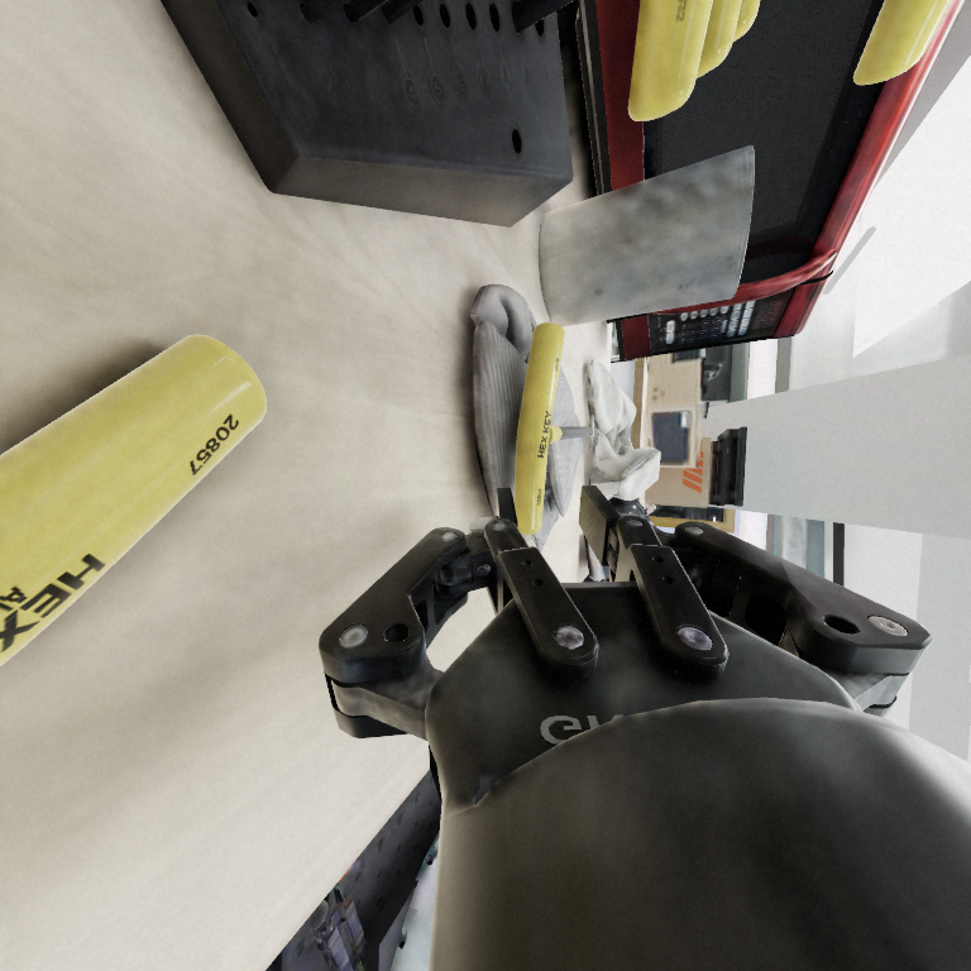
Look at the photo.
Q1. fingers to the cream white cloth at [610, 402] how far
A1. About 40.7 centimetres.

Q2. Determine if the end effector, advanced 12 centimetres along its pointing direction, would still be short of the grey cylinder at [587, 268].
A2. Yes.

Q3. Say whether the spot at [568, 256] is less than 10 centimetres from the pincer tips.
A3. No.

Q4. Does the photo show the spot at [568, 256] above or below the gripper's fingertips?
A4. Above.

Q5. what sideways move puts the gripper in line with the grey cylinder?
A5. Right: 5.8 centimetres.

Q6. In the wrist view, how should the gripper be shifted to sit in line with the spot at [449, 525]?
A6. Left: 5.0 centimetres; down: 2.2 centimetres.

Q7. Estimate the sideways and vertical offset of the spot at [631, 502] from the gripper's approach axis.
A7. Right: 21.1 centimetres; down: 16.1 centimetres.

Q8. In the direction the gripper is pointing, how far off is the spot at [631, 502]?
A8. About 34.9 centimetres.

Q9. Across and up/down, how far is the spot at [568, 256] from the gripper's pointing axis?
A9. Right: 4.3 centimetres; up: 14.5 centimetres.

